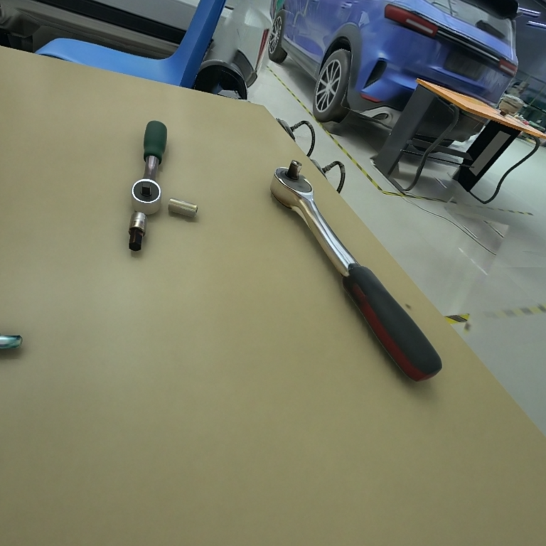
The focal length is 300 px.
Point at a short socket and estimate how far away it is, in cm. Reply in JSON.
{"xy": [191, 210], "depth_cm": 26.3}
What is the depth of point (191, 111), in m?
0.442
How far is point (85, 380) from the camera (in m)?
0.152
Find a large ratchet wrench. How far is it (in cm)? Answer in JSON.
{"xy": [414, 345], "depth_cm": 20.9}
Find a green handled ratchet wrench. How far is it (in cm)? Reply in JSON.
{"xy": [153, 143], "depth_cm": 30.7}
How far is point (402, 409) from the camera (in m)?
0.200
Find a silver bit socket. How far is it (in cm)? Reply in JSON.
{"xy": [137, 222], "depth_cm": 22.6}
